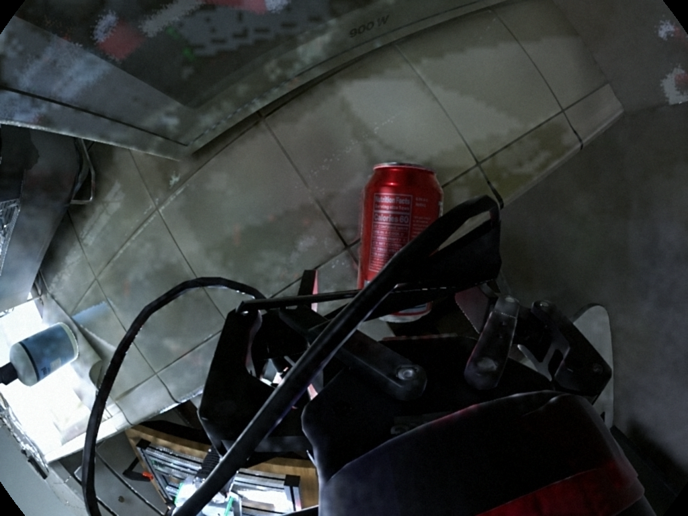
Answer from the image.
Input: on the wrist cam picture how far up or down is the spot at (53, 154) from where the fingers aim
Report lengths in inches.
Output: 4 inches up
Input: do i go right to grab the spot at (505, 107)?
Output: yes
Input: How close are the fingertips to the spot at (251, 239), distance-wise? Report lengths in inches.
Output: 6 inches
